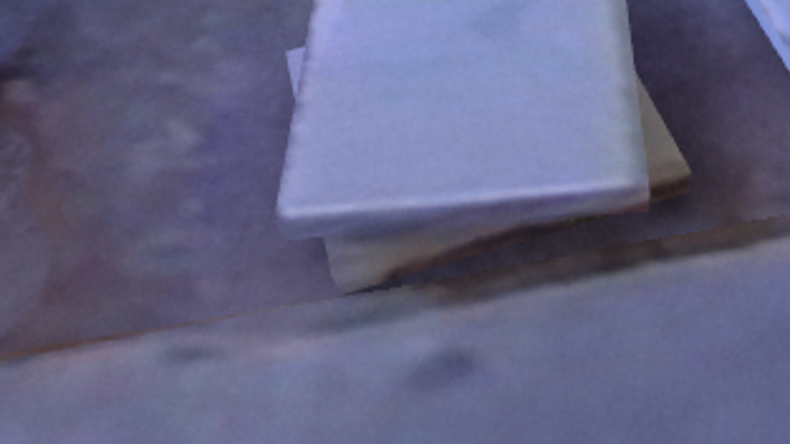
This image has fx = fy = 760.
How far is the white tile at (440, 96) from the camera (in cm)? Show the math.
Physical span ≈ 10.2 cm
Edges: (295, 108), (635, 81)
Apparent span = √((635 − 295)² + (108 − 81)²) = 341 px
Distance from the camera = focal length × physical span ÷ apparent span = 760 × 10.2 ÷ 341 = 22.7 cm
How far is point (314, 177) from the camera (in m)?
0.215
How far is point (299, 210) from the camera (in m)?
0.209
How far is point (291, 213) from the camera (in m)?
0.209
